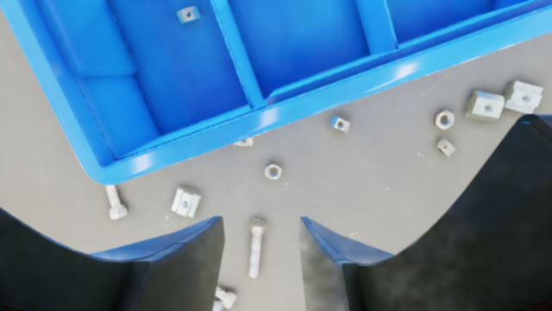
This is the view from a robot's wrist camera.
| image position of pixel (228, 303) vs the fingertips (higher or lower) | lower |
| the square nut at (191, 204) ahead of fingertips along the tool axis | 99 mm |
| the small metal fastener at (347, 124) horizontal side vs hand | right |
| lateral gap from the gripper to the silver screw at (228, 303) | 34 mm left |
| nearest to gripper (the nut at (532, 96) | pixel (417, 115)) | pixel (417, 115) |
